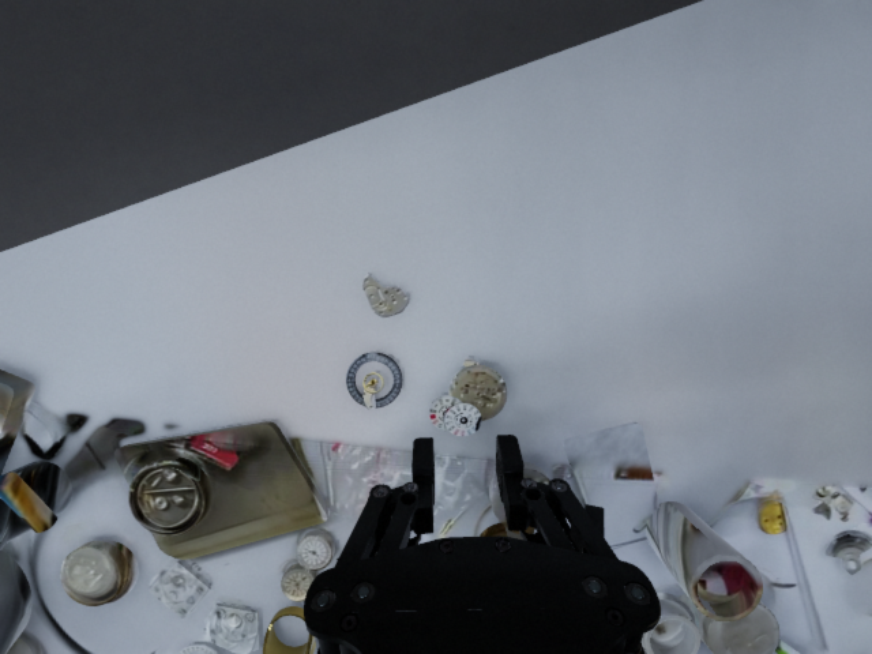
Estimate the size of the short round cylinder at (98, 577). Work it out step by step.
Actual size ≈ 2.9 cm
Edges: (72, 550), (116, 595)
Size in pixels = √((116 − 72)² + (595 − 550)²) = 63 px
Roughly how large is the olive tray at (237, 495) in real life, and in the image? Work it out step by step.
Actual size ≈ 7.8 cm
Edges: (130, 509), (301, 463)
Size in pixels = √((301 − 130)² + (509 − 463)²) = 177 px
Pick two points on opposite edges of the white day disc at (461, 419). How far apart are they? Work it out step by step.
Actual size ≈ 1.8 cm
Edges: (443, 419), (481, 419)
Size in pixels = 481 − 443 = 38 px
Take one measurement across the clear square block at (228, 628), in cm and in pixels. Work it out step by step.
Actual size ≈ 2.5 cm
Edges: (207, 628), (258, 628)
Size in pixels = 258 − 207 = 51 px
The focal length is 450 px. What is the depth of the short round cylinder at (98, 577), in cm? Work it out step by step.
Depth = focal length × actual size / size in pixels = 450 × 2.9 / 63 = 20.7 cm
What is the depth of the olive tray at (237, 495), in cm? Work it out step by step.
Depth = focal length × actual size / size in pixels = 450 × 7.8 / 177 = 19.8 cm
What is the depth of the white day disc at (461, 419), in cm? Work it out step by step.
Depth = focal length × actual size / size in pixels = 450 × 1.8 / 38 = 21.3 cm
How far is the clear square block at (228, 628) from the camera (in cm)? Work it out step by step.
Depth = focal length × actual size / size in pixels = 450 × 2.5 / 51 = 22.1 cm
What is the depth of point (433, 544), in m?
0.129
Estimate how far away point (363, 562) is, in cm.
12.5
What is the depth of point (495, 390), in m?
0.201
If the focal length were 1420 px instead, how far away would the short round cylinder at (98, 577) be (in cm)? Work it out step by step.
Depth = focal length × actual size / size in pixels = 1420 × 2.9 / 63 = 65.4 cm
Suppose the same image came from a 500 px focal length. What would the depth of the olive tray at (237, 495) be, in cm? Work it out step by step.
Depth = focal length × actual size / size in pixels = 500 × 7.8 / 177 = 22.0 cm
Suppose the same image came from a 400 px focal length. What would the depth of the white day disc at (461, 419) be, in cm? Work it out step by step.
Depth = focal length × actual size / size in pixels = 400 × 1.8 / 38 = 18.9 cm
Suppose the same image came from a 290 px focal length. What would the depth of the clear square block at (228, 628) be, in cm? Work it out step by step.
Depth = focal length × actual size / size in pixels = 290 × 2.5 / 51 = 14.2 cm
